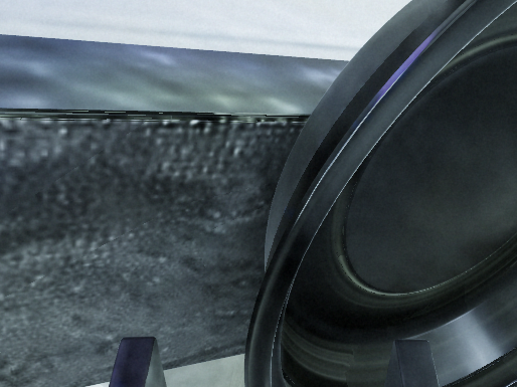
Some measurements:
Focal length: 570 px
> Relative to the gripper, how far over to the left or right is the spot at column 400, row 294?
(A) 45 mm to the left
(B) 45 mm to the right
B
> Along the approach direction, how far must the gripper still advance to reach the spot at column 400, row 294?
(A) 134 mm
(B) 63 mm
(C) 286 mm
(D) 29 mm
B
> Do you know how far the fingertips are from the spot at column 319, row 339?
(A) 73 mm
(B) 117 mm
A
